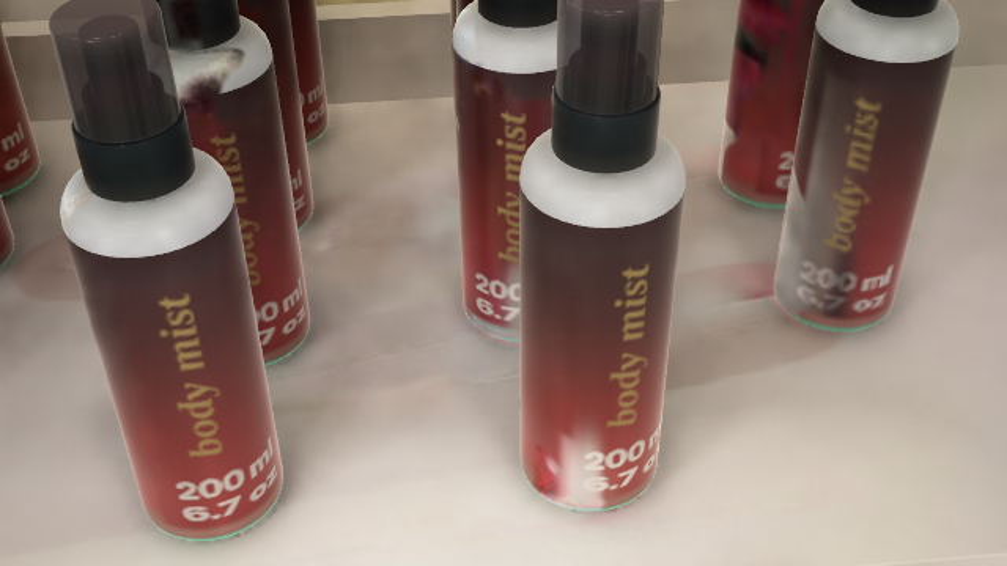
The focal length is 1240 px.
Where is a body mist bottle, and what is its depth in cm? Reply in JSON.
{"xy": [855, 73], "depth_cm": 40.9}
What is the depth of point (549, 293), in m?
0.355
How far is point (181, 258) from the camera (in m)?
0.330
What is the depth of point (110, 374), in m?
0.361
